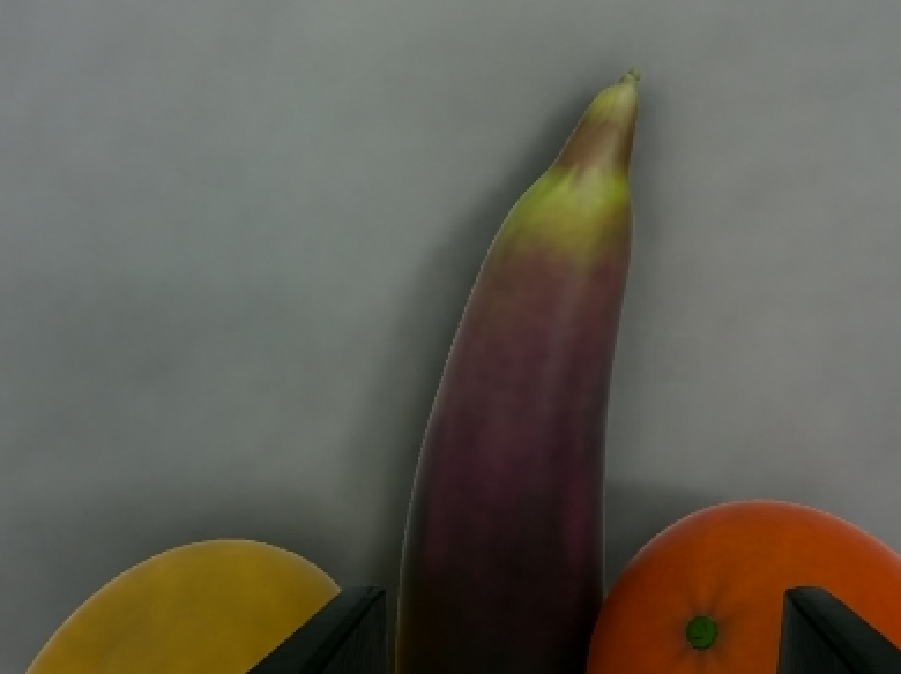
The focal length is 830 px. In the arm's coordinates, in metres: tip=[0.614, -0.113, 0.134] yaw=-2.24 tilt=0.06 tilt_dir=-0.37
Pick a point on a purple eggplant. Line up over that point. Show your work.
Purple eggplant: pixel (525, 388)
Spot straight below the gripper: (581, 494)
Error right in the image ~ -0.011 m
Error up in the image ~ 0.023 m
Image right, in the arm's axes = (cos(yaw), sin(yaw)) = (cos(-2.24), sin(-2.24)) = (-0.620, -0.784)
Image up, in the arm's axes = (-sin(yaw), cos(yaw)) = (0.784, -0.620)
Move = error right * image right + error up * image up = -0.011 * (-0.620, -0.784) + 0.023 * (0.784, -0.620) = (0.025, -0.006) m
New position = tip + move = (0.614, -0.113) + (0.025, -0.006) = (0.639, -0.119) m
Distance to move = sqrt(0.025**2 + (-0.006)**2) = 0.026 m
Lined up before the move (within 0.02 m)? 0.026 >= 0.02, so no
